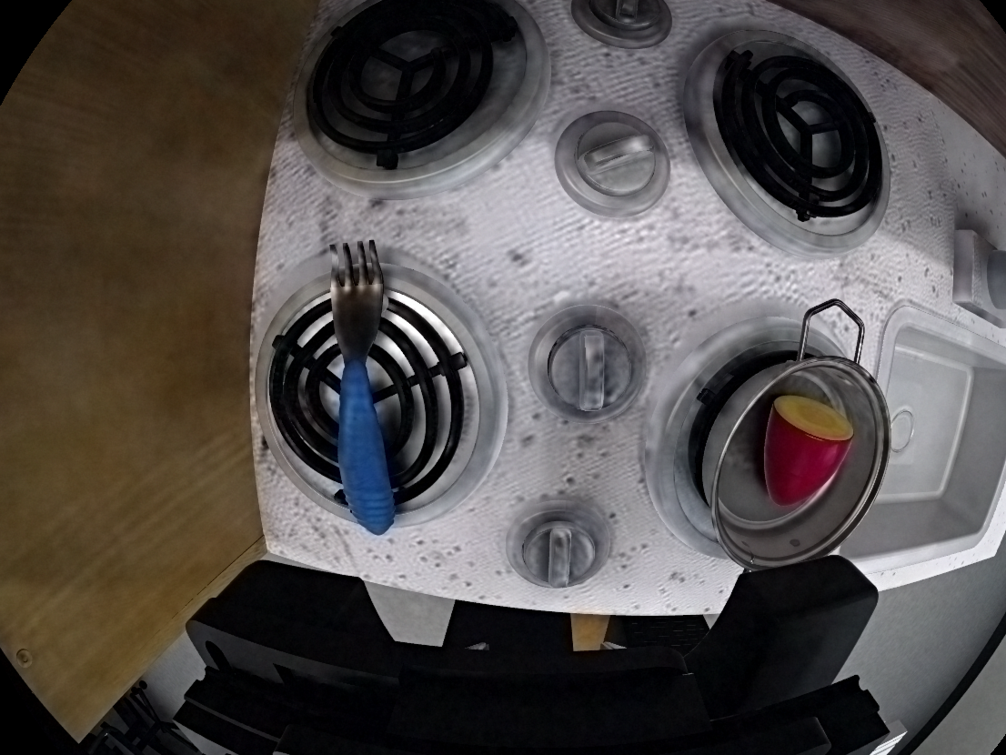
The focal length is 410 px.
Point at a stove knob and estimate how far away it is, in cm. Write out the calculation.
Location: (593, 374)
Edge pixels: (571, 332), (608, 406)
Span in pixels = sqrt((608 - 571)**2 + (406 - 332)**2) = 83 px
Physical span ~ 3.6 cm
Distance from the camera = focal length * physical span / span in pixels = 410 * 3.6 / 83 = 17.8 cm
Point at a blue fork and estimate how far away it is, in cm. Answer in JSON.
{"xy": [359, 321], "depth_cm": 16.2}
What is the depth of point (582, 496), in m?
0.195
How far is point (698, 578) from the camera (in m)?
0.203
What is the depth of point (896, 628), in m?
0.935
